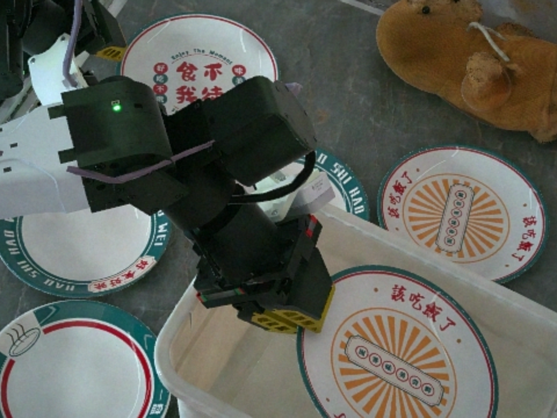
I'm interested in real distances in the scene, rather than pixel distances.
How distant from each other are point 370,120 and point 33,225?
392 millimetres

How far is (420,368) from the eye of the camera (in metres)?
1.111

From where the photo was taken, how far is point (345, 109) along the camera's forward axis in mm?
1508

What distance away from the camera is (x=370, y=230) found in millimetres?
1197

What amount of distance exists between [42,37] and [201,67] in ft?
0.787

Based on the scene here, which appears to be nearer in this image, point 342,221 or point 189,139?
point 189,139

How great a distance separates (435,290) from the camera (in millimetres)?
1143

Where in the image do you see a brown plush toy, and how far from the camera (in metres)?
(550, 79), 1.441 metres

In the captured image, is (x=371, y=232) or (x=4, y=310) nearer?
(x=371, y=232)

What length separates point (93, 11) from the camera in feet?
4.448

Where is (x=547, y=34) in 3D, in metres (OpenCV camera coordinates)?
(0.322, -0.209, 1.625)

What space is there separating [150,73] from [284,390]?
413mm

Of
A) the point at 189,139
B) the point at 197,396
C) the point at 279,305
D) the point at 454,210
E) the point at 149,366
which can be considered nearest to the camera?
the point at 189,139

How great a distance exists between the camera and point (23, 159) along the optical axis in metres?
0.899

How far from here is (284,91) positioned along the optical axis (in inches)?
38.25

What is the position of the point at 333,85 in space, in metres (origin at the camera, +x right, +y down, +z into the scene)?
(0.062, -0.139, 1.527)

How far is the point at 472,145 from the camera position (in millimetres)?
1465

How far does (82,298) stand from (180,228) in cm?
37.4
